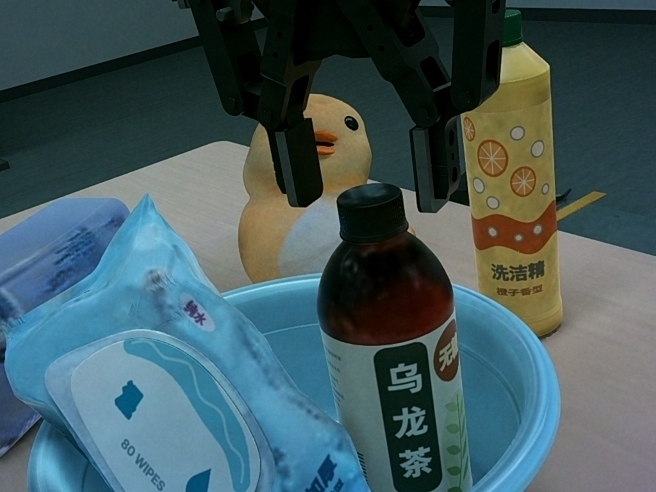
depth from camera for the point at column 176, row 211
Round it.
97cm
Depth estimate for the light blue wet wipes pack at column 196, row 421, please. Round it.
39cm
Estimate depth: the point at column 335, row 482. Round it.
39cm
